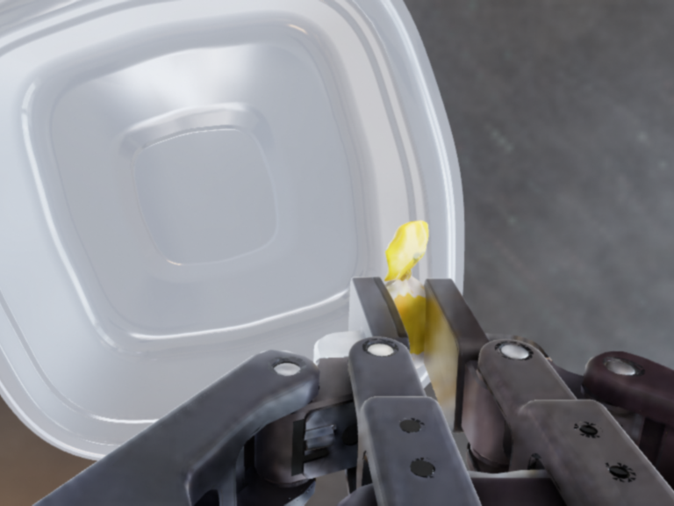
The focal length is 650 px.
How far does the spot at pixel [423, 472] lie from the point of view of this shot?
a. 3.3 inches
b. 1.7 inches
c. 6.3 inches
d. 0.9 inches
a
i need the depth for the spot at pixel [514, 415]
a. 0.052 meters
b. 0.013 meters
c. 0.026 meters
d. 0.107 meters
d
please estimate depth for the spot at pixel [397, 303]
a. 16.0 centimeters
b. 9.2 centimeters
a
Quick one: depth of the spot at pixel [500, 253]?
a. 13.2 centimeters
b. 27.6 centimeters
b
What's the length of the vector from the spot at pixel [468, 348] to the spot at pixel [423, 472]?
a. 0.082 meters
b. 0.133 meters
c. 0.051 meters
c
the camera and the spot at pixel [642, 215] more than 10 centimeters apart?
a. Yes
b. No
a
